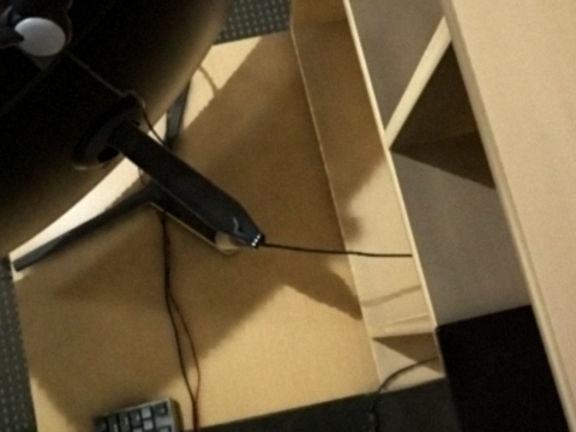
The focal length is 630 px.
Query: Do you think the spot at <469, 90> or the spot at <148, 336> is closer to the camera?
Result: spot at <469, 90>
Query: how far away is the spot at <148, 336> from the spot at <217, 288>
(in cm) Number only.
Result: 14.5
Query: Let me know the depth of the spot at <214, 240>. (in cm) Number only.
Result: 111.2
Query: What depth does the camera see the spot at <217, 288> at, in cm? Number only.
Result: 112.7
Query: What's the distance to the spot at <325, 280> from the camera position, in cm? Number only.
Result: 113.1
